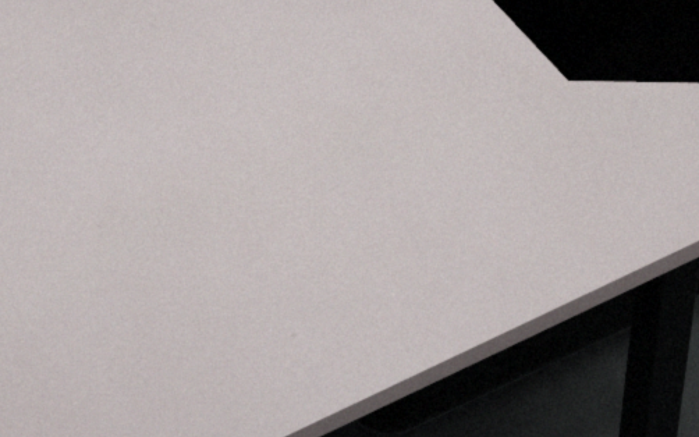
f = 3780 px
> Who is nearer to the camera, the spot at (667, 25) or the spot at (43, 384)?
the spot at (667, 25)
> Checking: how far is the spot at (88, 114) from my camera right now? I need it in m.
3.23 meters
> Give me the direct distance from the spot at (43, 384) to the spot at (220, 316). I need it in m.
0.16 meters
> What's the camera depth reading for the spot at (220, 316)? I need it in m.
3.10 meters
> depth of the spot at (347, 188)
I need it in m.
3.18 meters
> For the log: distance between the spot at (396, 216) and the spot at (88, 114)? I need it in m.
0.28 meters
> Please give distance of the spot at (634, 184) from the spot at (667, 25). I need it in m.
1.17 meters
